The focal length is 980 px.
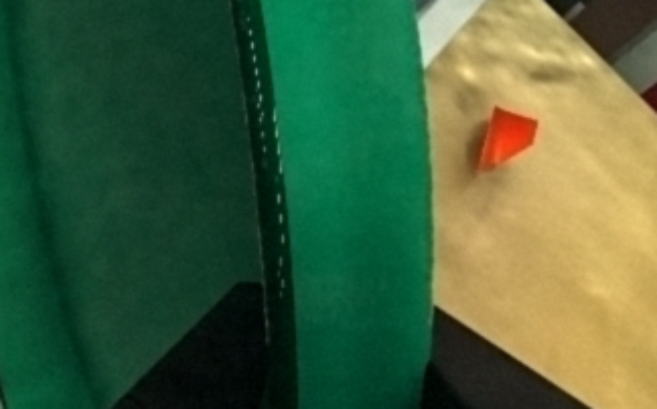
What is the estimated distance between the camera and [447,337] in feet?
0.307

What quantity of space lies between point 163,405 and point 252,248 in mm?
47

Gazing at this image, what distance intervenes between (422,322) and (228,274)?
49 mm

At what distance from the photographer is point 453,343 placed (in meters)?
0.092

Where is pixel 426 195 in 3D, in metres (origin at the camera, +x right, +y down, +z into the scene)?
(0.008, -0.001, 0.081)

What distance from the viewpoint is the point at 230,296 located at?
0.101 m

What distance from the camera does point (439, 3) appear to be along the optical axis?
409 millimetres

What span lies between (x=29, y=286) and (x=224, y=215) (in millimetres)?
114

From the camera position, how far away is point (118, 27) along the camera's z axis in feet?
0.494

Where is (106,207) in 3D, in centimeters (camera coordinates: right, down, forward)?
(-4.0, 0.1, 17.5)

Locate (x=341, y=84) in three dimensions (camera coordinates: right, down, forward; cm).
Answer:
(0.1, -0.9, 7.1)

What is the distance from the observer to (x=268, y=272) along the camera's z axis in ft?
0.222

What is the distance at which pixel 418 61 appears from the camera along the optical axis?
80 mm

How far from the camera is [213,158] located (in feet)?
0.410

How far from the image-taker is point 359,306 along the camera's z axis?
0.075 m

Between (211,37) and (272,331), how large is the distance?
58mm
